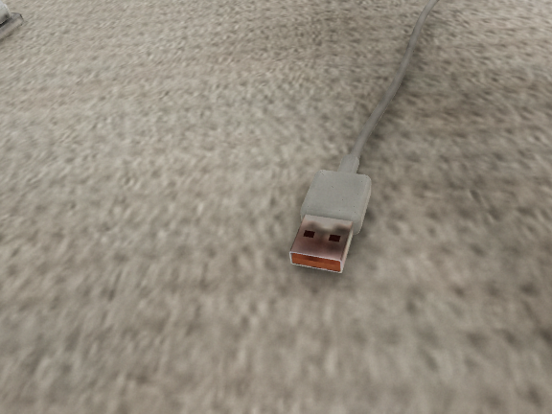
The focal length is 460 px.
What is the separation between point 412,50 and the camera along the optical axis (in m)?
0.17

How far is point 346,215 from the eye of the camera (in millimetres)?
106

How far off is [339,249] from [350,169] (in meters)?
0.03

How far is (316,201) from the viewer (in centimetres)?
11.1

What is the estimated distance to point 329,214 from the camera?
0.354 feet

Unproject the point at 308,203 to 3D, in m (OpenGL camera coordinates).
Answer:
(0.008, 0.001, -0.111)

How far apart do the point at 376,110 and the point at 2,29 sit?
0.21 metres

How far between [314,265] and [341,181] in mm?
24

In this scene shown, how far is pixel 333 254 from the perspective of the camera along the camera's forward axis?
0.327 feet

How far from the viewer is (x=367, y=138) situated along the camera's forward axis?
0.13 m

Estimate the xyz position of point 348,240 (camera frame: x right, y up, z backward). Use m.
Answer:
(0.017, -0.008, -0.103)

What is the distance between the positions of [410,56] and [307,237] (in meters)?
0.10

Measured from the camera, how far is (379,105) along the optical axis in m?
0.14

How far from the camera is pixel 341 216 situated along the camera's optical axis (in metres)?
0.11

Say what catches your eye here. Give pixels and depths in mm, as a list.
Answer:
- cable [364,137]: 133 mm
- gray usb plug [336,211]: 108 mm
